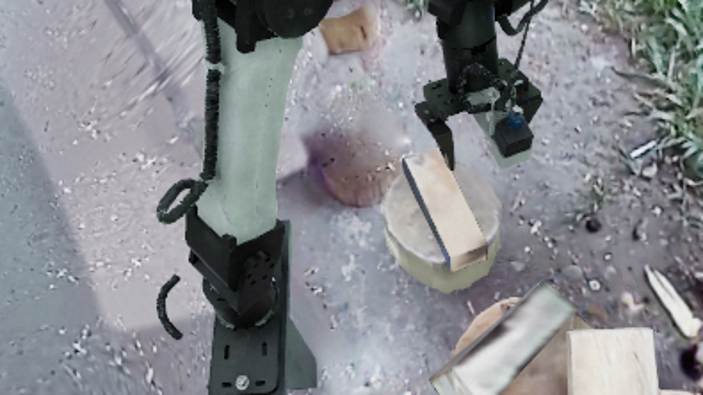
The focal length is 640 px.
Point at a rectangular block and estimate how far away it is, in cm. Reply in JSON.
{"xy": [431, 178], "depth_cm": 89.9}
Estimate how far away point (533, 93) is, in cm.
69.6
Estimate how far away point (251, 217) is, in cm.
54.9
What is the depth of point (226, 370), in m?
0.66
